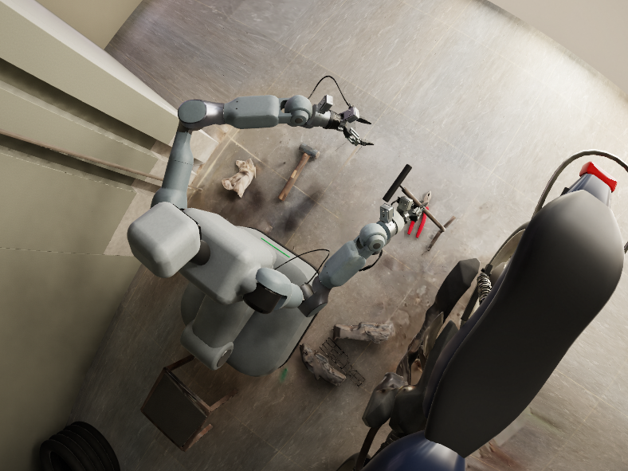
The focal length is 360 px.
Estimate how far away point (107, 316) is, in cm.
179.2
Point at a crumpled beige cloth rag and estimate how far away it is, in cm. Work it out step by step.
Position in the image: (244, 166)
Edges: (230, 190), (251, 160)
Size in pixels = √((251 - 230)² + (190 - 160)²) = 37 px
Real size ≈ 19.5 cm
Distance = focal length × real size / size in pixels = 360 × 19.5 / 37 = 189.7 cm
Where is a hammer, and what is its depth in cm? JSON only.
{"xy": [309, 152], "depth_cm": 178.9}
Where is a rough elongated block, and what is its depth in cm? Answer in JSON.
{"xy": [371, 331], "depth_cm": 161.5}
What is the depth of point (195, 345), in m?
1.303
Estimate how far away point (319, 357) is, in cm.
165.5
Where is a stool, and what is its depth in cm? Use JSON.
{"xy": [177, 422], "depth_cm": 140.9}
